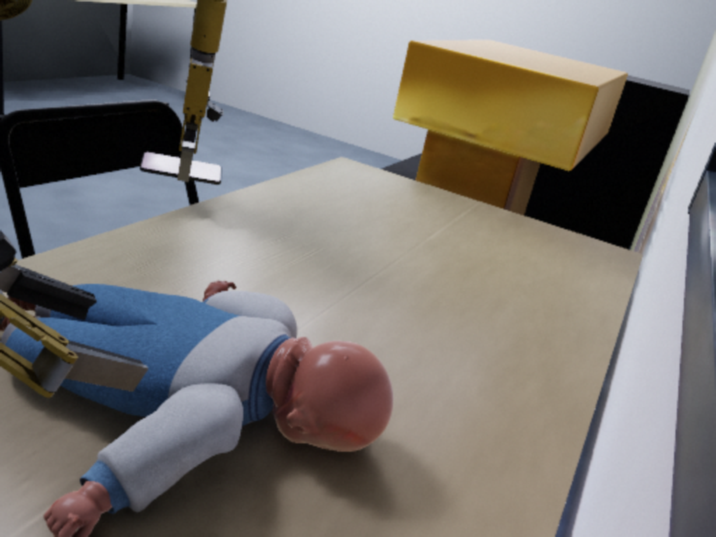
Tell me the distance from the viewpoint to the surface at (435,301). Its depth is about 4 feet.
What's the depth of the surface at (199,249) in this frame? About 4 feet from the camera.
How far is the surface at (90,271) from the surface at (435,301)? roughly 2 feet
